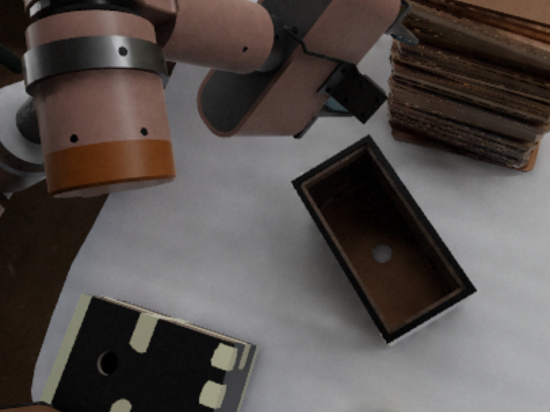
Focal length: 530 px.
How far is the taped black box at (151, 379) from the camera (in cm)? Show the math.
Physical size ≈ 23.2 cm
Edges: (59, 348), (239, 409)
Size in pixels = sqrt((239 - 59)^2 + (409 - 348)^2) = 190 px
Distance from the camera = focal length * physical size / size in pixels = 530 * 23.2 / 190 = 64.7 cm
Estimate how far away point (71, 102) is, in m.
0.208
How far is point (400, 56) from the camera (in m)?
0.585
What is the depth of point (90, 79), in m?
0.208
